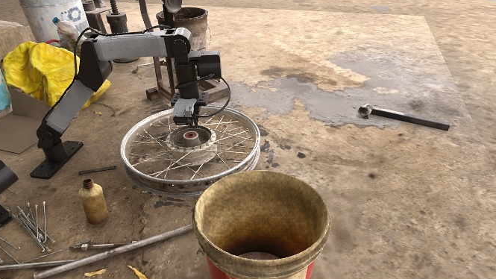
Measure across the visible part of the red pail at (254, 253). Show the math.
True span: about 20.3 cm
Endpoints: (208, 267), (330, 230)
Span in the image = sqrt((330 - 208)^2 + (267 - 230)^2) = 127 px
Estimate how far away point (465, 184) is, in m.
0.904
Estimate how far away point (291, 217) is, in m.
0.624
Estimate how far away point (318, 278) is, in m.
0.673
